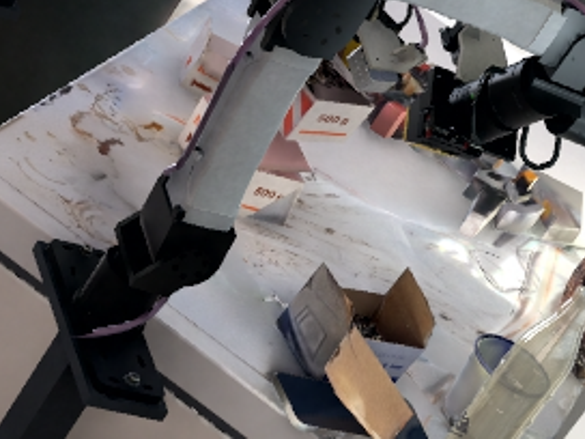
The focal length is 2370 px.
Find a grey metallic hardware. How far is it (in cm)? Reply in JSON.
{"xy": [519, 209], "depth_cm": 279.7}
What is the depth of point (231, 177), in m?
2.054
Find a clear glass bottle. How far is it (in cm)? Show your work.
Location: (515, 373)
Opposite edges: (505, 354), (556, 391)
Size in pixels = sqrt((556 - 505)^2 + (391 - 354)^2) = 63 px
Actual size: about 5.8 cm
Distance from the camera = focal length * actual size / size in pixels = 2370 * 5.8 / 63 = 218.2 cm
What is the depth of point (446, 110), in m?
2.167
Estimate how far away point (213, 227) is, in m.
2.071
